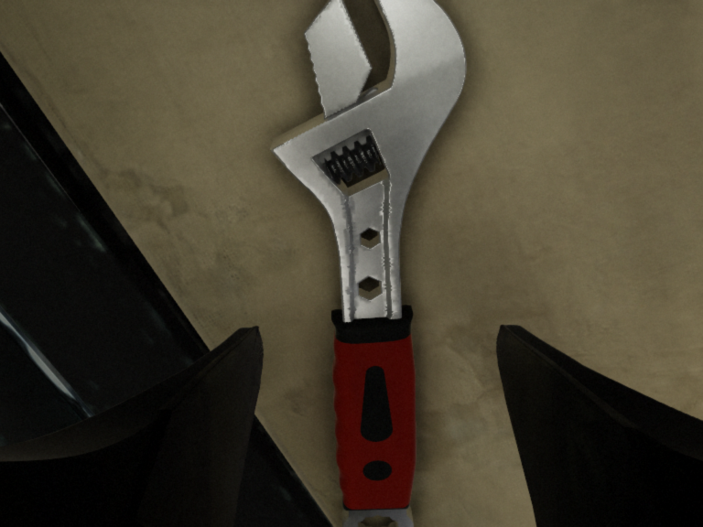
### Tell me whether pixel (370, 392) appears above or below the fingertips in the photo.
below

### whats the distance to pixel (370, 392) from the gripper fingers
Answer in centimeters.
6.9 cm

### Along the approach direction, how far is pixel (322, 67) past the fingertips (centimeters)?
6.6 cm

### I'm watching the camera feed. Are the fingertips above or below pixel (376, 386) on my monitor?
above

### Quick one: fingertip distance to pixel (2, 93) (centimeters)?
16.4 cm

